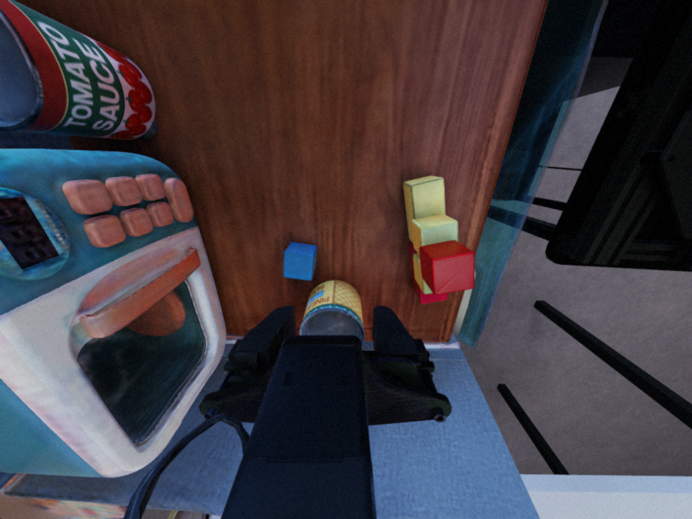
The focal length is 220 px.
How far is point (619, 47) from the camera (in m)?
0.338
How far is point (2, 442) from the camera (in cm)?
13.0
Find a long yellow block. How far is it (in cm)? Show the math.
Position in the image: (432, 188)
Opposite edges: (406, 211), (445, 206)
Apparent size = sqrt((445 - 406)^2 + (211 - 206)^2) = 39 px
Physical size: about 3.6 cm
Distance from the camera = focal length * physical size / apparent size = 220 * 3.6 / 39 = 20.3 cm
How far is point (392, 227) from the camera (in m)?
0.231
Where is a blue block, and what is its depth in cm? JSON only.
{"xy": [297, 252], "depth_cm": 21.3}
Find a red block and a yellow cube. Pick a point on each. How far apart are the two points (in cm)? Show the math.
Red block: at (449, 276), depth: about 15.5 cm
Yellow cube: at (426, 232), depth: about 17.3 cm
Difference across the image: about 3.4 cm
Depth difference = 17.3 - 15.5 = 1.8 cm
Straight-line distance = sqrt(difference across the image^2 + depth difference^2) = sqrt(3.4^2 + 1.8^2) = 3.8 cm
